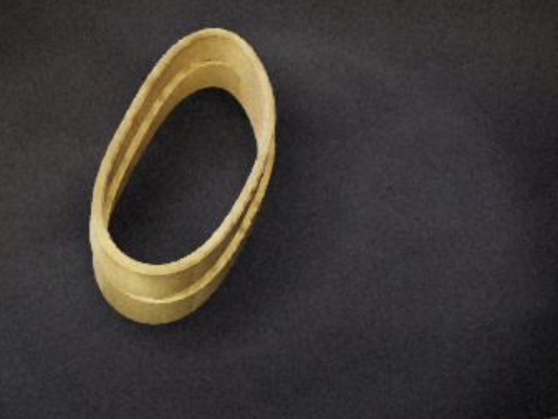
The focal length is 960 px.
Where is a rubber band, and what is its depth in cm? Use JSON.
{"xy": [194, 272], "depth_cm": 13.1}
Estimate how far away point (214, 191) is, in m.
0.16
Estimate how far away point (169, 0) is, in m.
0.18
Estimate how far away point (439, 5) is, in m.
0.17
